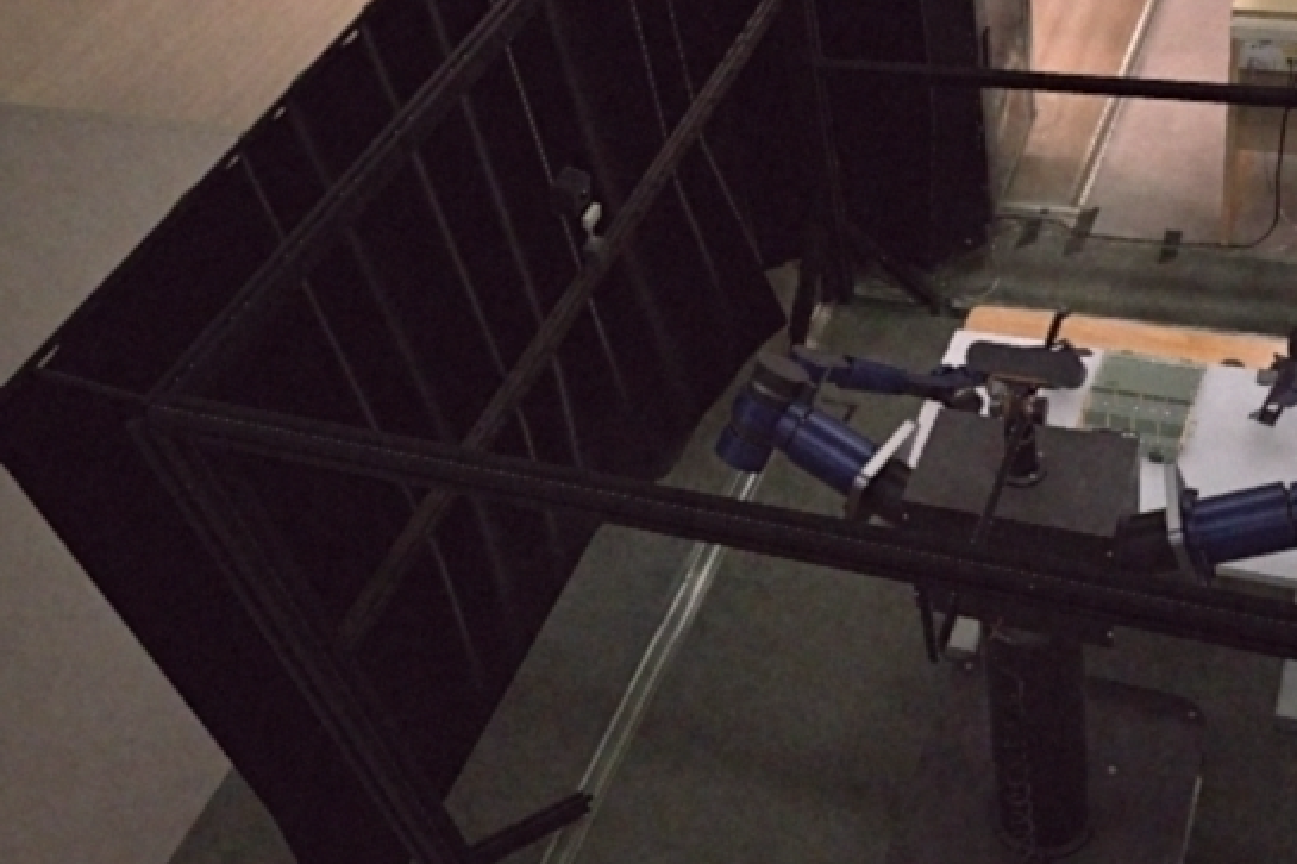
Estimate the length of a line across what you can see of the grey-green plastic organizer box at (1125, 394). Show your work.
Real size ≈ 19.6 cm
Endpoints: (1091, 383), (1189, 416)
Apparent size = sqrt((1189 - 1091)^2 + (416 - 383)^2) = 103 px
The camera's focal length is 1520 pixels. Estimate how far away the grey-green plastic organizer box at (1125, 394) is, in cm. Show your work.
Depth = focal length * real size / apparent size = 1520 * 19.6 / 103 = 289.2 cm
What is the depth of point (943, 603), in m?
2.204
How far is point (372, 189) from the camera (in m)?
2.230
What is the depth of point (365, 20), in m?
2.530
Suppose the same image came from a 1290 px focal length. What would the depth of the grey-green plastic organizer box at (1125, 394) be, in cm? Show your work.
Depth = focal length * real size / apparent size = 1290 * 19.6 / 103 = 245.5 cm
